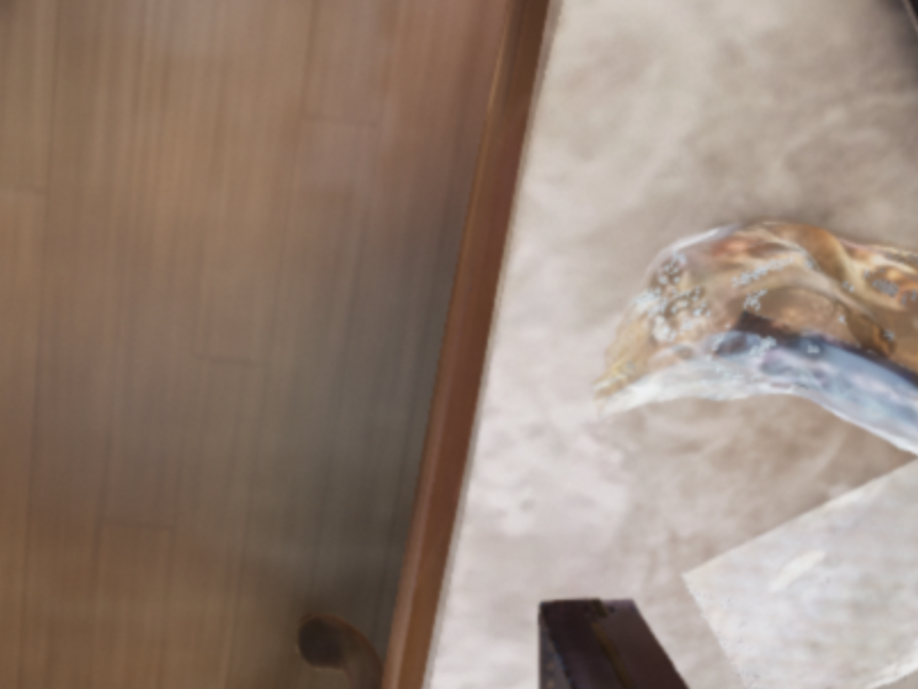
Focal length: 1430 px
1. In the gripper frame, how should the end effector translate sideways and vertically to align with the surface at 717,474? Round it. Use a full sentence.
To line the gripper up with the surface at 717,474 in its own frame, it should move 11 cm to the right and 8 cm down.
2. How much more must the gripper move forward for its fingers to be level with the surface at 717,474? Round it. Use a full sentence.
The approach depth from the fingertips to the surface at 717,474 is about 32 cm.
